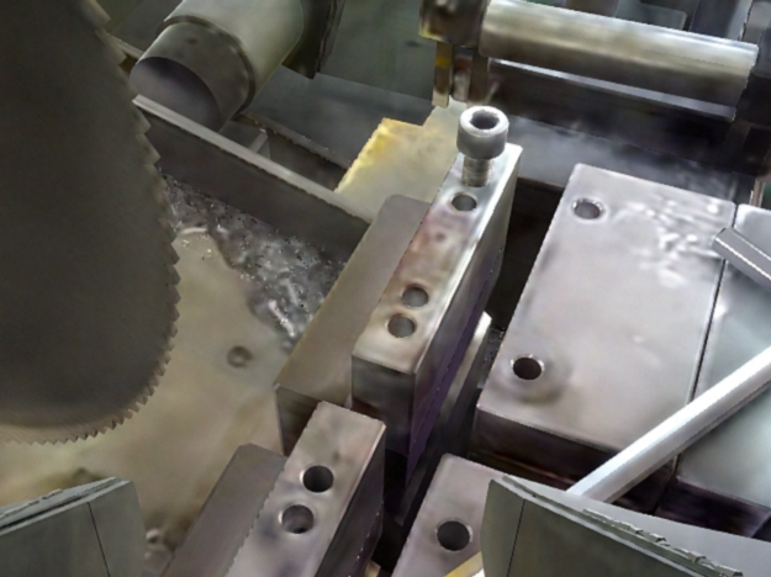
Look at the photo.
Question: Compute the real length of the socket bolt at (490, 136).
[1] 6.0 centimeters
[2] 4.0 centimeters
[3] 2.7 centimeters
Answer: 3

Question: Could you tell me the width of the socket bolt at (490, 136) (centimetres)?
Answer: 1.6 centimeters

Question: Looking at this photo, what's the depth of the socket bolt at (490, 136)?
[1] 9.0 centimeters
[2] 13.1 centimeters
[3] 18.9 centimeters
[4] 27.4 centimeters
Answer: 4

